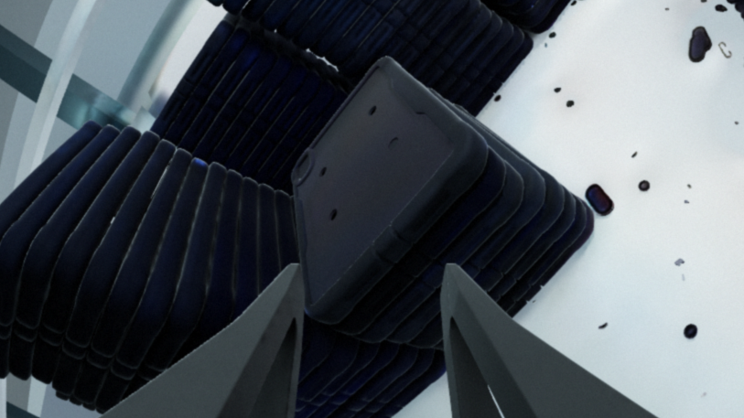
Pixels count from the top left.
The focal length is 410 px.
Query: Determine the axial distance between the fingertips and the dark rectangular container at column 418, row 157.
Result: I'd say 4.8 in.
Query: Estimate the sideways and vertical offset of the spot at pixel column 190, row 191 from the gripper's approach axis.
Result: In the gripper's own frame, pointing the fingers straight at the spot at pixel column 190, row 191 calls for a shift of 5.6 in to the left and 3.3 in down.
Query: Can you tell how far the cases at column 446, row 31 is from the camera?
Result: The cases at column 446, row 31 sit about 14.9 in away.
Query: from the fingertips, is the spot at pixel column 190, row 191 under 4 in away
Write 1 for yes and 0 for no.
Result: 0
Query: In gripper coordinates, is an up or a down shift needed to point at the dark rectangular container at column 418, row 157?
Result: To aim directly at the dark rectangular container at column 418, row 157, the end effector must shift, in its own frame, down.
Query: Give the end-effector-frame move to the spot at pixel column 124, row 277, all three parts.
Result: You'd move 5.3 in to the left, 2.5 in down and 2.2 in forward.
